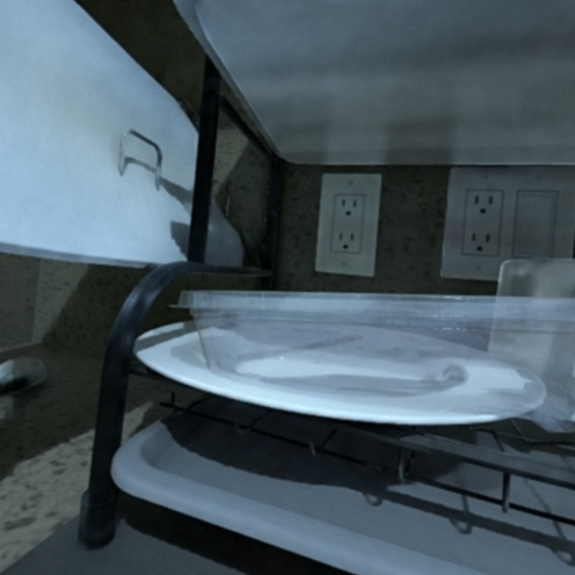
### With the clear plastic container located at (327, 356) as zero, what's the depth of the white plate located at (170, 351)? (Unit: metres)
0.063 m.

### From this vantage point, how far off is the spot at (349, 117)? (Unit: metres)
0.249 m.

### Compare the spot at (464, 78) with the spot at (96, 569): which one is closer to the camera?
The spot at (96, 569).

### Which would the camera see as farther away: the spot at (72, 108) or the spot at (87, 248)?
The spot at (72, 108).

### In this image, is the spot at (166, 361) over 0.4 m away from the camera? True or false?
False.

